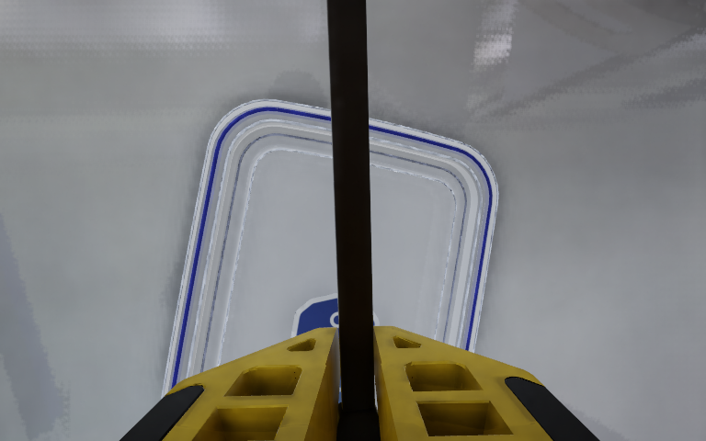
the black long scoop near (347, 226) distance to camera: 8.0 cm
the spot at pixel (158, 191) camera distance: 14.9 cm
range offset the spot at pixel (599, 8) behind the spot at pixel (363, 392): 9.8 cm
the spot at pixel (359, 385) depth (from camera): 8.6 cm
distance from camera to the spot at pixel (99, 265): 14.6 cm
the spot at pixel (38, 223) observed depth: 14.2 cm
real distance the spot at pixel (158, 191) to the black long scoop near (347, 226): 10.4 cm
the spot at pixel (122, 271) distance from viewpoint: 14.8 cm
